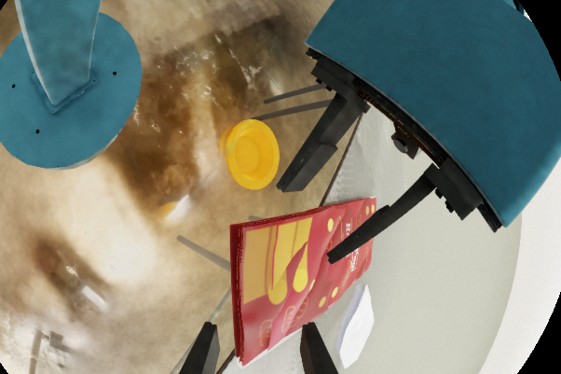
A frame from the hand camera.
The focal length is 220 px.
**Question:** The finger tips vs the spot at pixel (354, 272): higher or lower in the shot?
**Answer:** lower

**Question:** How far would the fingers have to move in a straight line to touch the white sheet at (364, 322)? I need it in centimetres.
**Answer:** around 40.3 centimetres

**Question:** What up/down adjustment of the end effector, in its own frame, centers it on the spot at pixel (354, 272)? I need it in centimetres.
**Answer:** down: 2.9 centimetres

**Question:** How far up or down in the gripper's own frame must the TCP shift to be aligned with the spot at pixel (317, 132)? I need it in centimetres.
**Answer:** up: 11.9 centimetres

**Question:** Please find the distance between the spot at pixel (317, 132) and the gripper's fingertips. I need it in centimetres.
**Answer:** around 12.4 centimetres

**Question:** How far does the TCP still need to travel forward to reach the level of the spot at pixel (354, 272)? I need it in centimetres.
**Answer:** around 14.0 centimetres

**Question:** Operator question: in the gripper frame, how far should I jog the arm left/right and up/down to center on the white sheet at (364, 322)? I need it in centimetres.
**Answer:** right: 22.3 centimetres / down: 21.8 centimetres

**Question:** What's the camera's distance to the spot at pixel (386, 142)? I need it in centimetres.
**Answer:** around 37.5 centimetres

